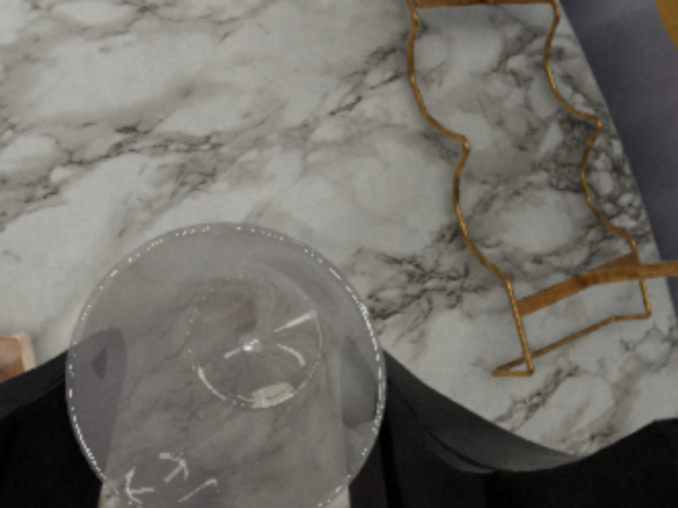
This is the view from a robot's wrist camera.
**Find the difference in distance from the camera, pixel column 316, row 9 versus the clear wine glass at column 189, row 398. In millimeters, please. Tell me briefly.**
Roughly 277 mm.

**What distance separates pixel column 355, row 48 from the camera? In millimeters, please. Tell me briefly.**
It's about 459 mm away.

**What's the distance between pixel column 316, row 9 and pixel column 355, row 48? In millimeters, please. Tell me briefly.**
About 42 mm, straight-line.

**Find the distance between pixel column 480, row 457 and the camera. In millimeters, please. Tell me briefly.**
74 mm from the camera.

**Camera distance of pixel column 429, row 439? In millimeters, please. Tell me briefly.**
Estimated at 87 mm.

